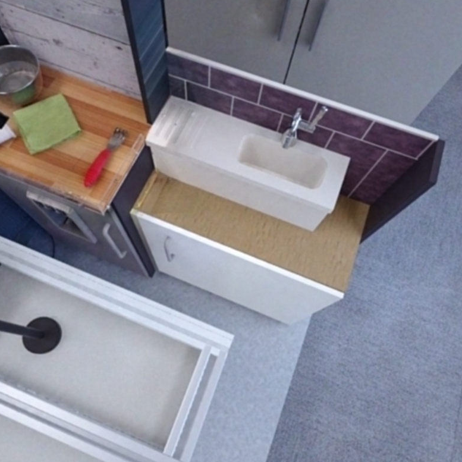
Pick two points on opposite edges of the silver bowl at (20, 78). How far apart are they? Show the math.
Physical size ~ 12.1 cm
Edges: (1, 45), (13, 105)
Size in the image = sqrt((13 - 1)**2 + (105 - 45)**2) = 61 px
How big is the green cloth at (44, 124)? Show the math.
Physical size ~ 10.5 cm
Edges: (20, 134), (73, 113)
Size in the image = sqrt((73 - 20)**2 + (134 - 113)**2) = 57 px
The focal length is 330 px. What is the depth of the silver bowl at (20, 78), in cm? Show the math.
Depth = focal length * physical size / size in the image = 330 * 12.1 / 61 = 65.5 cm
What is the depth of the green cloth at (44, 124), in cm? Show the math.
Depth = focal length * physical size / size in the image = 330 * 10.5 / 57 = 60.8 cm
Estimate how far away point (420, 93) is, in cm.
100.6
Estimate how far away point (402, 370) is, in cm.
104.3
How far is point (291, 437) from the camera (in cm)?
97.4
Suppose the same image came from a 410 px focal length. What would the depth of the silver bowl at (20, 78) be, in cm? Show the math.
Depth = focal length * physical size / size in the image = 410 * 12.1 / 61 = 81.3 cm
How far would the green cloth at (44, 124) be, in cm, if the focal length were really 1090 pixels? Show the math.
Depth = focal length * physical size / size in the image = 1090 * 10.5 / 57 = 200.8 cm
